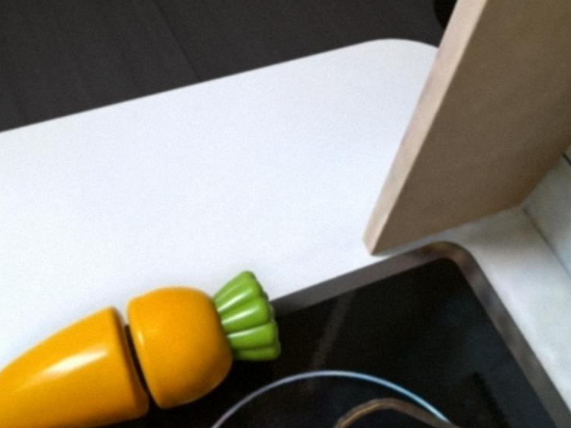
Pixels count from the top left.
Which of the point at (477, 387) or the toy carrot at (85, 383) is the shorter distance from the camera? The toy carrot at (85, 383)
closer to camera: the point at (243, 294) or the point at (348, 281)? The point at (243, 294)
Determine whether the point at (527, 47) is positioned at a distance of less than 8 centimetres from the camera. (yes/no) No
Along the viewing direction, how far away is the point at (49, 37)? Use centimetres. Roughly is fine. ~105 centimetres
